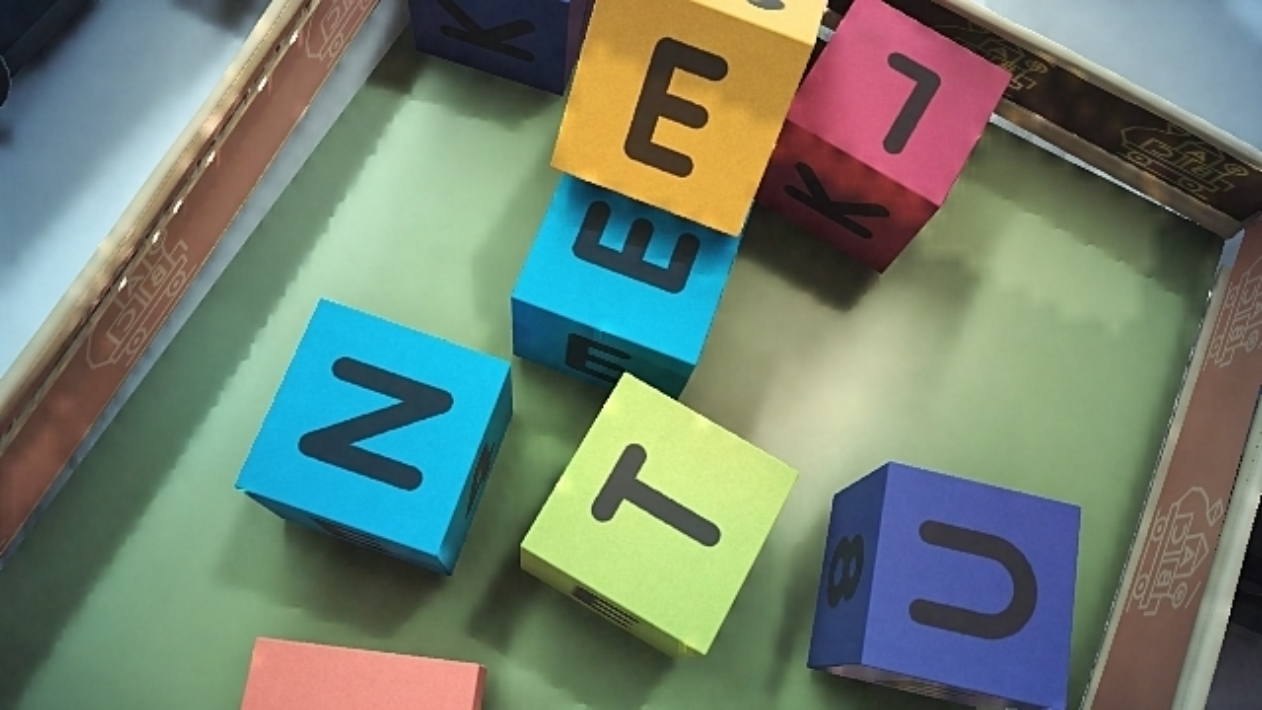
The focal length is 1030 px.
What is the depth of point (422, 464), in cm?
24.1
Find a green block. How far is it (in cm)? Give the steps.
Pixel: (683, 537)
Opposite edges: (566, 467), (748, 572)
Size in the image = sqrt((748 - 566)^2 + (572 - 467)^2) = 210 px
True size: about 4.9 cm
Distance = focal length * true size / size in the image = 1030 * 4.9 / 210 = 24.0 cm
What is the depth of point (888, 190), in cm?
28.2
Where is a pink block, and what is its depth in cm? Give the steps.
Pixel: (862, 137)
Opposite edges: (818, 238), (934, 31)
Size in the image = sqrt((934 - 818)^2 + (238 - 31)^2) = 237 px
True size: about 6.8 cm
Distance = focal length * true size / size in the image = 1030 * 6.8 / 237 = 29.6 cm
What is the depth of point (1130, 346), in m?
0.32
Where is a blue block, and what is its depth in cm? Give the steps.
Pixel: (399, 421)
Opposite edges: (275, 396), (488, 474)
Size in the image = sqrt((488 - 275)^2 + (474 - 396)^2) = 227 px
True size: about 5.8 cm
Distance = focal length * true size / size in the image = 1030 * 5.8 / 227 = 26.3 cm
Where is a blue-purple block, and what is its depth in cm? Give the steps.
Pixel: (955, 567)
Opposite edges: (822, 566), (1074, 606)
Size in the image = sqrt((1074 - 822)^2 + (606 - 566)^2) = 255 px
True size: about 6.5 cm
Distance = focal length * true size / size in the image = 1030 * 6.5 / 255 = 26.3 cm
